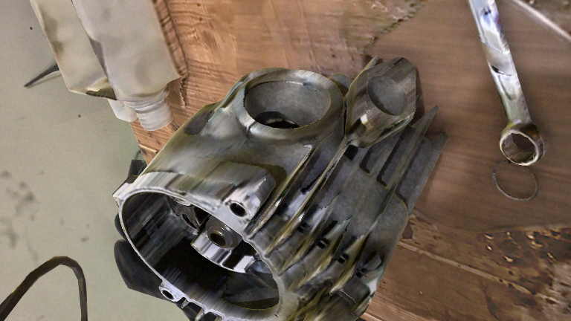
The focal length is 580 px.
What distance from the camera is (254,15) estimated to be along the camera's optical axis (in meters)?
0.37

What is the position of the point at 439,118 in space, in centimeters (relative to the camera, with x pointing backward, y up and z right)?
(-30.6, 2.2, 8.1)

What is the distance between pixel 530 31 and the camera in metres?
0.24

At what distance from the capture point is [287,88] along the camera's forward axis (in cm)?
28.4

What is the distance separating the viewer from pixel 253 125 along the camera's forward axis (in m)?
0.25

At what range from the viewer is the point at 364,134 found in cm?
25.0

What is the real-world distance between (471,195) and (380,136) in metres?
0.09

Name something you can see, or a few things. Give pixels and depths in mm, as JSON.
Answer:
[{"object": "combination wrench", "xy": [497, 45], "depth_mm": 253}, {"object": "thin washer", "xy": [514, 198], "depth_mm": 295}]

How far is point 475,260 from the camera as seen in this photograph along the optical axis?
13.54 inches

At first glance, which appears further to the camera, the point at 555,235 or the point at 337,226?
the point at 555,235

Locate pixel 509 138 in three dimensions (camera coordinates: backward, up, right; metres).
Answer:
(-0.276, 0.010, 0.107)

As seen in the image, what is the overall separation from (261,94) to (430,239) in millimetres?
155

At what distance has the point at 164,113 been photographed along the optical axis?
473 millimetres

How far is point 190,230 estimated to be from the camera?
1.036ft

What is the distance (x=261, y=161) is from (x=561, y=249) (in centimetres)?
16.3

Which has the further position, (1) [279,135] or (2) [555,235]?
(2) [555,235]

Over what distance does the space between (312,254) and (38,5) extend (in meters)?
0.34

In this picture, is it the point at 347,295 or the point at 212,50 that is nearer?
the point at 347,295
